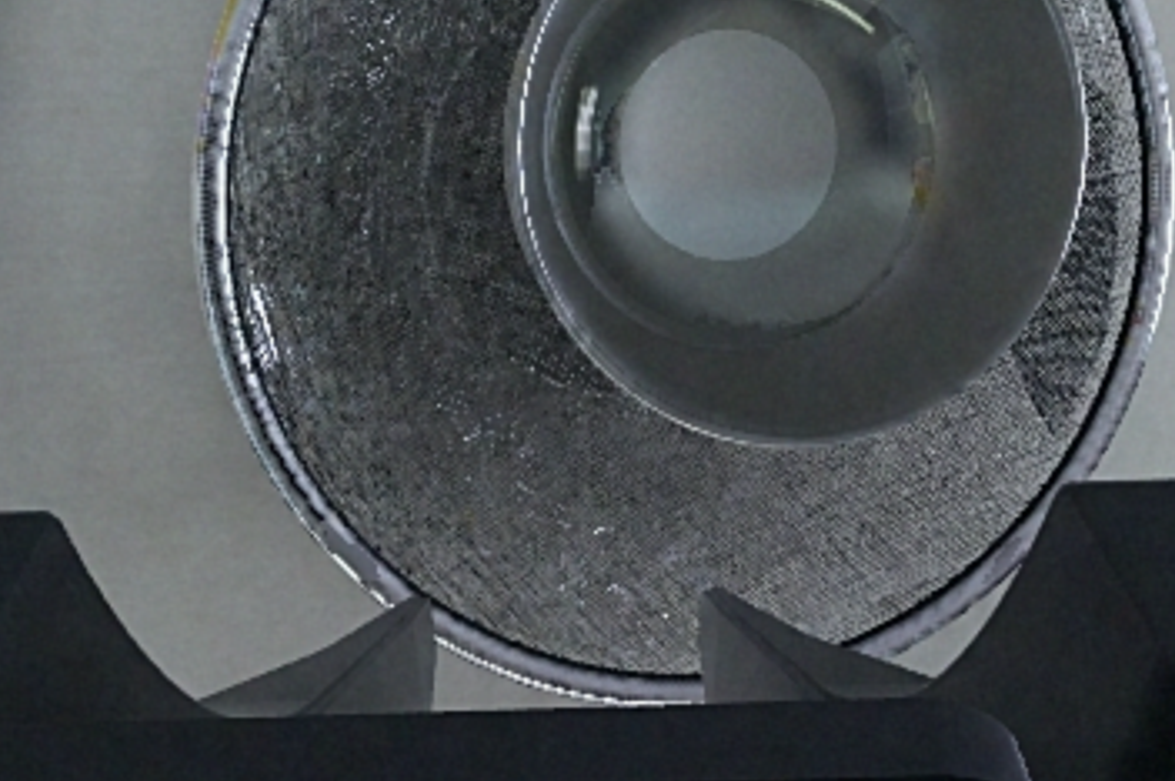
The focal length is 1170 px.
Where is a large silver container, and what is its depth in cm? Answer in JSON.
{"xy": [228, 312], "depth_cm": 22.6}
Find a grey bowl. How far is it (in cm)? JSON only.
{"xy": [689, 161], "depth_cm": 29.0}
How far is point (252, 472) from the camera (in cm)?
30.7
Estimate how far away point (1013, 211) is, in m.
0.286
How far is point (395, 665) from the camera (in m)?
0.128
